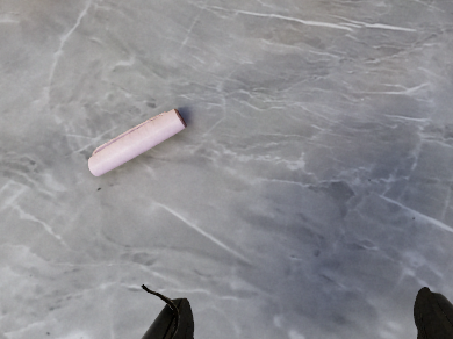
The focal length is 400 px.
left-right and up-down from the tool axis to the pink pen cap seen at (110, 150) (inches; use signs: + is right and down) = -4.2, 1.0
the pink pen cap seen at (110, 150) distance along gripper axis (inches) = 5.3
